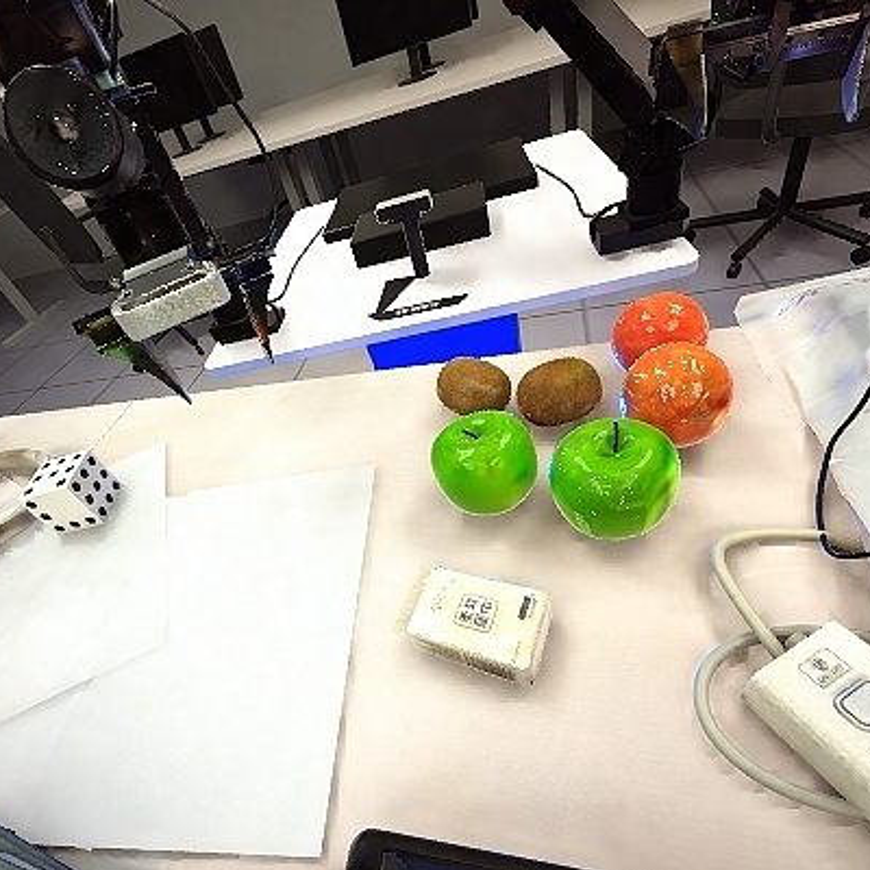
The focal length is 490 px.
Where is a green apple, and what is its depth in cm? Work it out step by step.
Location: (492, 477)
Opposite edges: (435, 480), (534, 447)
Span in the image = √((534 - 435)² + (480 - 447)²) = 104 px
True span ≈ 7.6 cm
Depth = focal length · true span / span in the image = 490 · 7.6 / 104 = 35.8 cm
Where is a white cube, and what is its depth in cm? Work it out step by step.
Location: (79, 496)
Opposite edges: (47, 526), (99, 460)
Span in the image = √((99 - 47)² + (526 - 460)²) = 84 px
True span ≈ 8.4 cm
Depth = focal length · true span / span in the image = 490 · 8.4 / 84 = 49.0 cm
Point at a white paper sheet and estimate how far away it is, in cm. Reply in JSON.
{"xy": [262, 664], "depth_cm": 35.2}
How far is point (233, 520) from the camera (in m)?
0.469
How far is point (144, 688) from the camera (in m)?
0.364
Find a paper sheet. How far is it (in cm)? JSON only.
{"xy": [51, 597], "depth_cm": 46.3}
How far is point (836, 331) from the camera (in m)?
0.403
